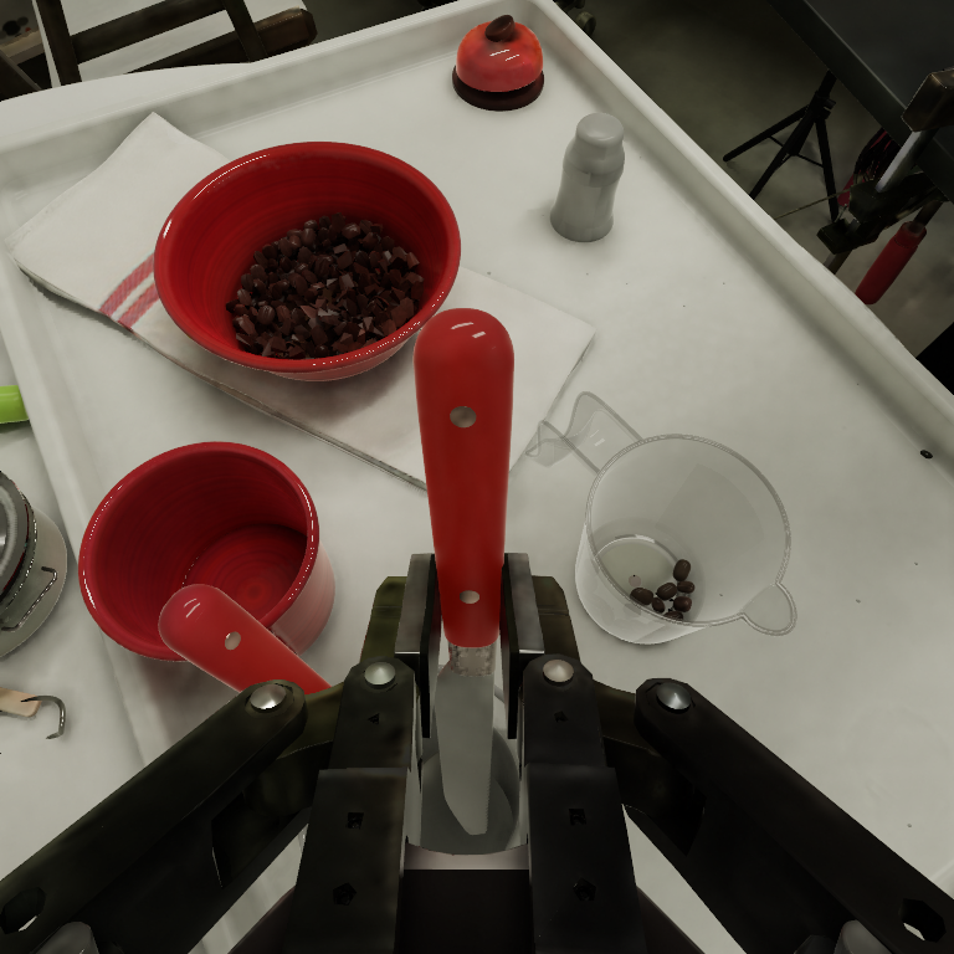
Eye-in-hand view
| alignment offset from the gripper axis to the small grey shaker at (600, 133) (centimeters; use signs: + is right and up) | (+7, +11) |
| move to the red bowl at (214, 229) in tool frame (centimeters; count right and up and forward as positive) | (-15, +6, +27) |
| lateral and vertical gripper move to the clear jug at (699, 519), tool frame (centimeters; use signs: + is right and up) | (+11, -6) |
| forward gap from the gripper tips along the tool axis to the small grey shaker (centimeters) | 30 |
